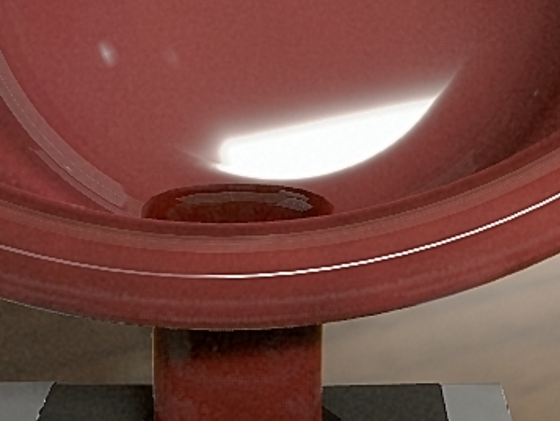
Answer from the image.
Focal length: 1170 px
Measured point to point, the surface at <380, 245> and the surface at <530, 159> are 1cm apart.
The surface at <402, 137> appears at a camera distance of 15cm.
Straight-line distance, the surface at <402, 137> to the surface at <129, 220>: 8cm.
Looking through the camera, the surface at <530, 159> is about 7cm away.
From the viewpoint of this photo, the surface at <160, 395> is 8cm away.
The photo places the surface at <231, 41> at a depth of 15cm.
